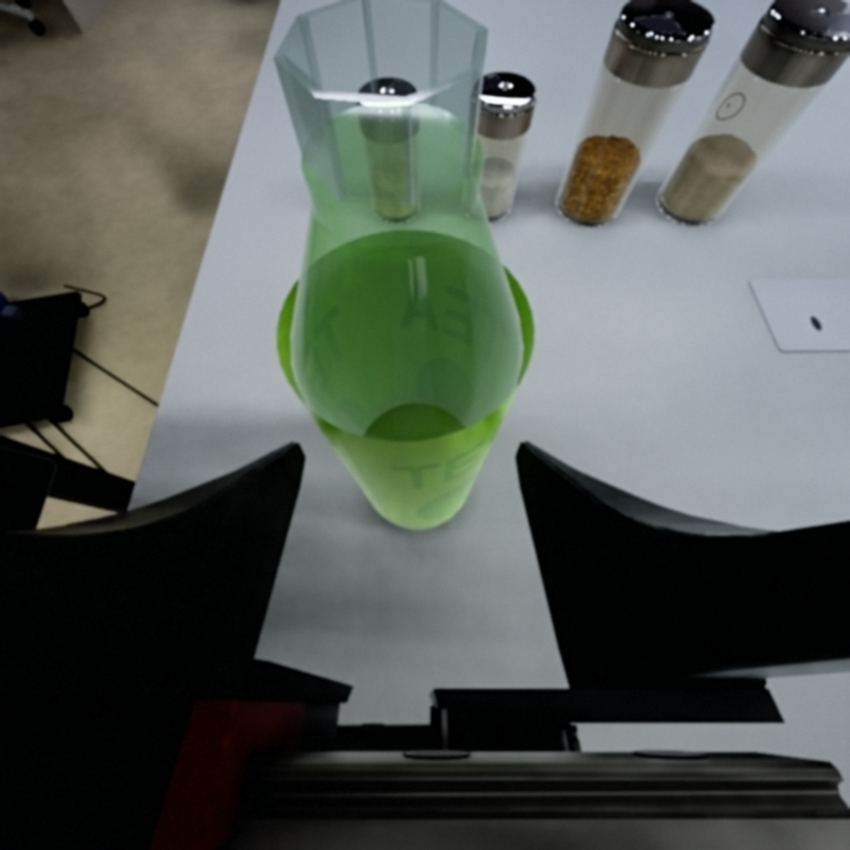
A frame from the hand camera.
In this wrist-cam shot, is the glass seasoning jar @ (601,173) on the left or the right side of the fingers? right
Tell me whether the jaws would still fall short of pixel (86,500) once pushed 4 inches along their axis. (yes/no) no
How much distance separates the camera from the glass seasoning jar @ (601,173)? about 11.1 inches
